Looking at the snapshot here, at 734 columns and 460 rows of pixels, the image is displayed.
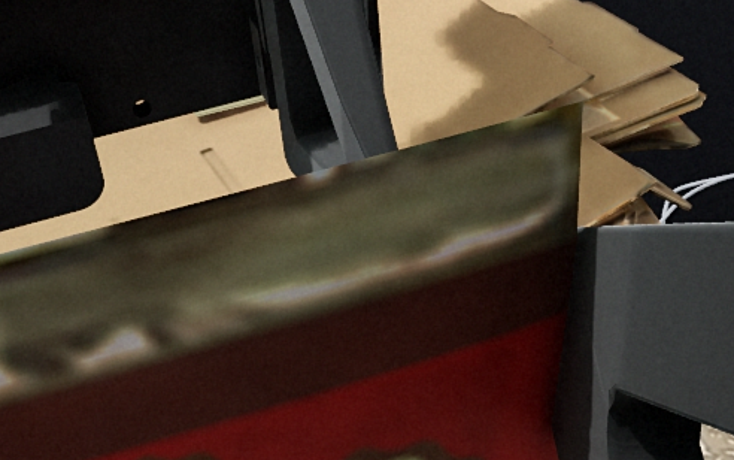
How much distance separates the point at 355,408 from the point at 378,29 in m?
0.143

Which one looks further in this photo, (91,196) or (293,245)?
(91,196)

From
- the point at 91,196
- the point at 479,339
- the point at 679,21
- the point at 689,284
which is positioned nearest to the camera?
the point at 689,284

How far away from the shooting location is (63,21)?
218mm

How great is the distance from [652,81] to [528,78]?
71mm

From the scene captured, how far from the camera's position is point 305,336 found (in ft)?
0.243

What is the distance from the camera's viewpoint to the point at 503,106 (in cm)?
52.3

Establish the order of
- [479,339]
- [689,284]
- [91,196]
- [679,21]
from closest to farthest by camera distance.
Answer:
[689,284] → [479,339] → [91,196] → [679,21]

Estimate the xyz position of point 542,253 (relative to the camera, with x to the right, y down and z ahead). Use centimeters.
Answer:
(1.2, 0.2, 7.8)

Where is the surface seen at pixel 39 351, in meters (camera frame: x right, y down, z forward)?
(-0.020, 0.007, 0.069)

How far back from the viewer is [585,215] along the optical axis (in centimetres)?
48.0

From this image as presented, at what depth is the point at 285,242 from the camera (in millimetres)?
70

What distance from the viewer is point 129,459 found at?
7.4 centimetres

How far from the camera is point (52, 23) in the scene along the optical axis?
0.712ft

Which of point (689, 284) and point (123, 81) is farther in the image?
point (123, 81)

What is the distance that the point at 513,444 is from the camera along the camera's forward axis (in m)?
0.085

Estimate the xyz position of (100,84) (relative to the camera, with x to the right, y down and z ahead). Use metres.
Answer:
(-0.053, -0.029, 0.228)

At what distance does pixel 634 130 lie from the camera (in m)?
0.539

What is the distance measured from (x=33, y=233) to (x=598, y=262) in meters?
0.446

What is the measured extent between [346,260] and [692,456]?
2.4 centimetres

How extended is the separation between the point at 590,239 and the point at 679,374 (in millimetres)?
16

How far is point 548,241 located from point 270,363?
0.066 ft

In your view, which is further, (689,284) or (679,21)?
(679,21)
